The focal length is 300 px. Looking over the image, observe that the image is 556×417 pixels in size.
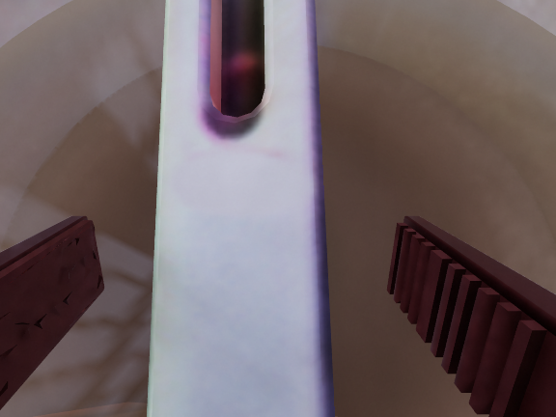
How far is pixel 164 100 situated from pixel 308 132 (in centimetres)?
4.5

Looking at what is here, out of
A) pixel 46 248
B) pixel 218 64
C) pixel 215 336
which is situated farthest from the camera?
pixel 218 64

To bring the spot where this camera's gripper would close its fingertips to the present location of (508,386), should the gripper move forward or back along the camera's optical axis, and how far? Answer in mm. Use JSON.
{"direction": "back", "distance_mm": 36}

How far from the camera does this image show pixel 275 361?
3.03 inches

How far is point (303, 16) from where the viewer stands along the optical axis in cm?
8.9

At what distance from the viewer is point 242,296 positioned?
0.261 ft

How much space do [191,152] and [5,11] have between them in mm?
119

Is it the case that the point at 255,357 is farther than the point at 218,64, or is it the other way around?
the point at 218,64

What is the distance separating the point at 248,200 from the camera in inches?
3.27

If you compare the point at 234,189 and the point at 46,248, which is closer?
the point at 46,248

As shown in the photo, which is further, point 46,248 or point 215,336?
point 215,336

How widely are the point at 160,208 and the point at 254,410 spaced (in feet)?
0.194

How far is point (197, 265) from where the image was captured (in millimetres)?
82

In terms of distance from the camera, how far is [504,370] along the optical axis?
4.6cm

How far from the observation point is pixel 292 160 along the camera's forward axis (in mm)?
83

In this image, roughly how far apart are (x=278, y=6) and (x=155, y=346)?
104 millimetres

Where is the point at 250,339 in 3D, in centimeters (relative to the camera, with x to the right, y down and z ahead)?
(-0.8, 3.4, 7.8)

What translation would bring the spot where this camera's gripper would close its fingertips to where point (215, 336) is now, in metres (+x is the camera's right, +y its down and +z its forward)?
(-0.008, 0.021, -0.003)

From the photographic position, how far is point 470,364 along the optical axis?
53mm

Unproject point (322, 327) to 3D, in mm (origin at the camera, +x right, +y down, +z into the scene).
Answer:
(11, 31, 78)

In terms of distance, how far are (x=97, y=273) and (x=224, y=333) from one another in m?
0.038

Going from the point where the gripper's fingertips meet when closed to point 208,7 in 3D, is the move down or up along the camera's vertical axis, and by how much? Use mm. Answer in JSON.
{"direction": "up", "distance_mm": 77}

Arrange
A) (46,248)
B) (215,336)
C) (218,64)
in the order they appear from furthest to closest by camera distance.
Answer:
(218,64) > (215,336) > (46,248)

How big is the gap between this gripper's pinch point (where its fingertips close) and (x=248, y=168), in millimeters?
24

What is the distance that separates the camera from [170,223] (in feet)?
0.275

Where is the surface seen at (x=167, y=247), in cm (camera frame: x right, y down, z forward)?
(-3.2, 1.1, 8.3)
